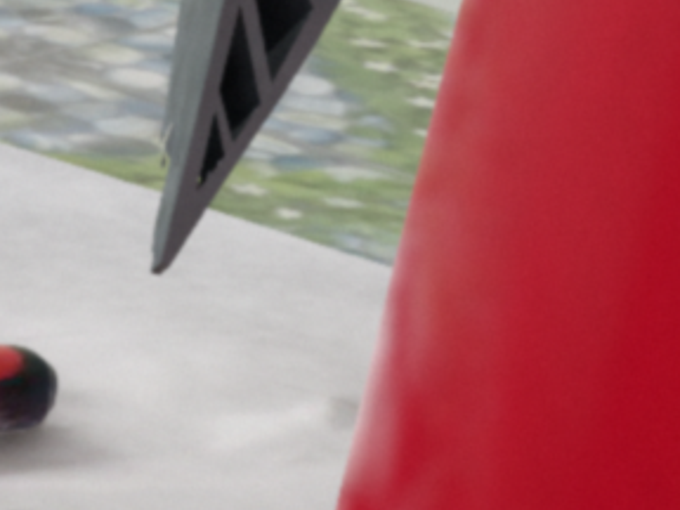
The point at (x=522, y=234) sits 18 inches from the camera.
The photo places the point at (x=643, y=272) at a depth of 17 inches.
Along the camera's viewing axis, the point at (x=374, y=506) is 19 inches out.
